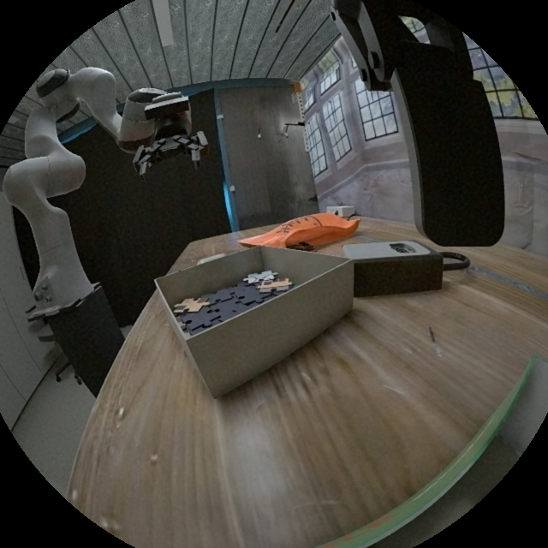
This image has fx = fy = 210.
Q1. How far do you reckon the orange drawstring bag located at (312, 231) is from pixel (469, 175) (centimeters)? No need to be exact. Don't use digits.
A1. forty-one centimetres

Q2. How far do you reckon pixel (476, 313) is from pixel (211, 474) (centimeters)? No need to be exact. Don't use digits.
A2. twenty-four centimetres

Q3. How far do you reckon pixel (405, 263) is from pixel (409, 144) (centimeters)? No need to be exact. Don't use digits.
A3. twenty centimetres

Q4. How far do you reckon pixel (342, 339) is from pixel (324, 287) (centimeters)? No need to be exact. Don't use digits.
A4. four centimetres

